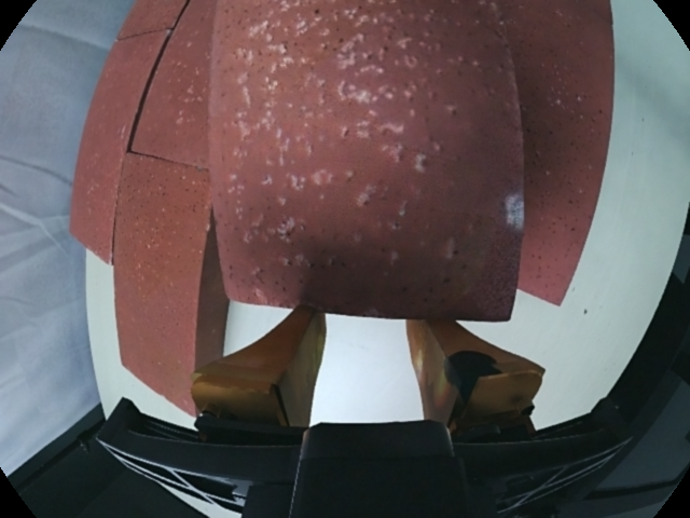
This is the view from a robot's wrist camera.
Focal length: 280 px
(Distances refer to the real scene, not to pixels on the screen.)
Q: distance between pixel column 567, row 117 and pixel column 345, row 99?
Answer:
approx. 14.8 centimeters
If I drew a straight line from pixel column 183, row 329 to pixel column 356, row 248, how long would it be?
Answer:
approx. 18.2 centimeters
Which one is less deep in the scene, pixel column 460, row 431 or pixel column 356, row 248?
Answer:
pixel column 460, row 431
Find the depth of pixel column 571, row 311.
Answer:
approx. 18.3 centimeters
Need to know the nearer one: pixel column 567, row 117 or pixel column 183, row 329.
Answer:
pixel column 567, row 117
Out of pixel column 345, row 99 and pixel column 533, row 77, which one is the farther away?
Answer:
pixel column 533, row 77
